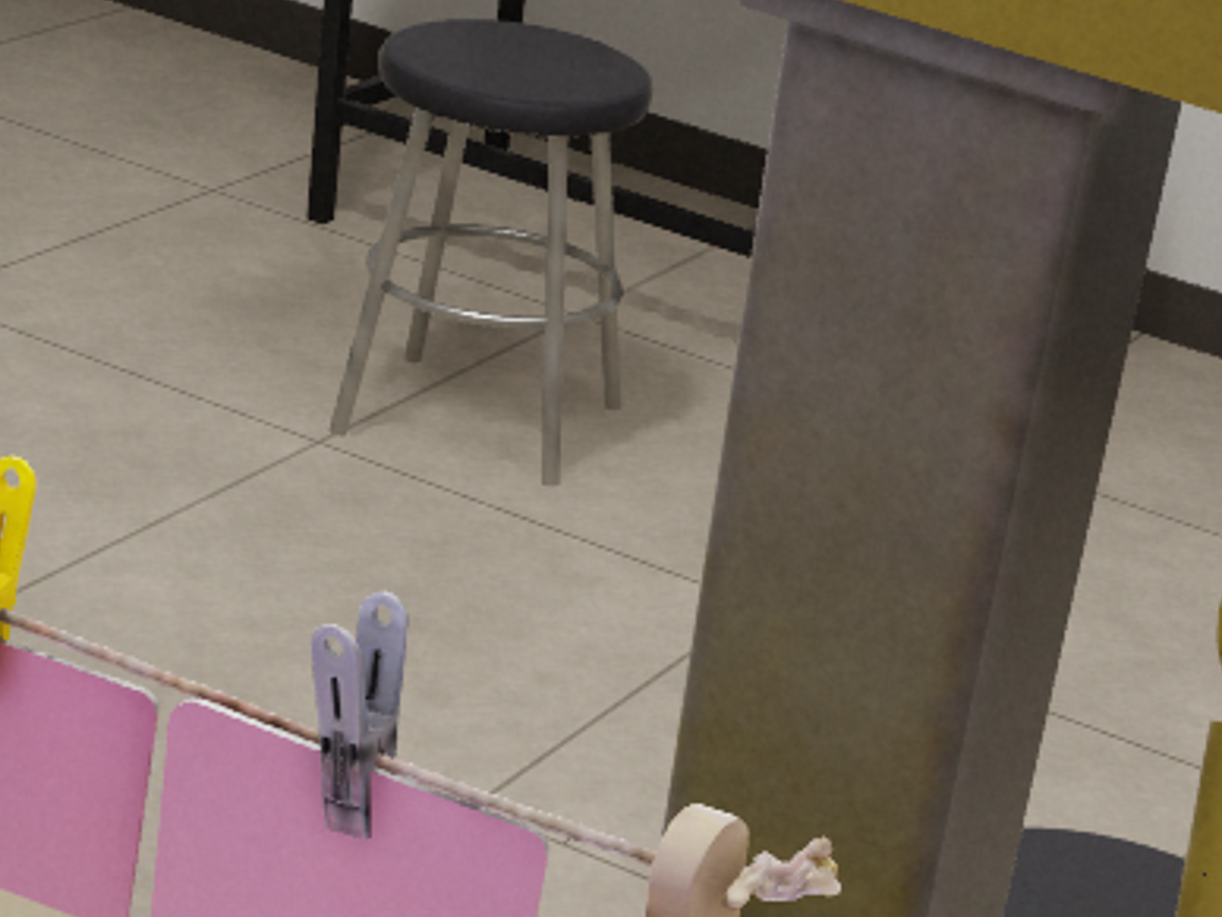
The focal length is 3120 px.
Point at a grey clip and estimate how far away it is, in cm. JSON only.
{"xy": [344, 732], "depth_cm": 70.4}
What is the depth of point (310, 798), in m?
0.721
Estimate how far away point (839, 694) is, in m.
1.248
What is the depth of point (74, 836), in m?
0.761
